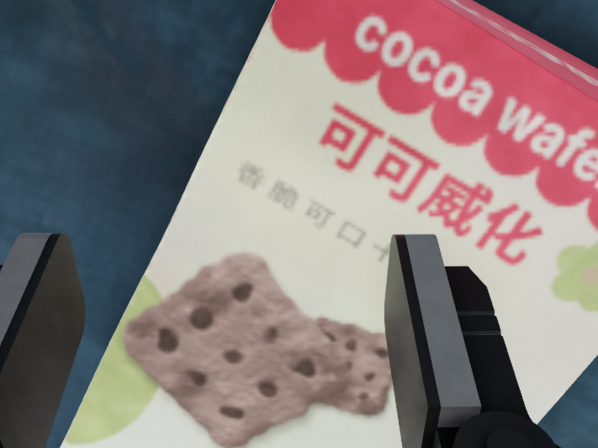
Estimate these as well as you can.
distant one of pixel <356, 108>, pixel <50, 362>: Pixel <356, 108>.
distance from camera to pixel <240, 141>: 0.158 meters.
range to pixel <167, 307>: 0.176 meters.
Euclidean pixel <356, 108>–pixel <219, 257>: 0.047 meters.
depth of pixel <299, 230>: 0.163 meters.
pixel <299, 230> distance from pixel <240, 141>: 0.024 meters.
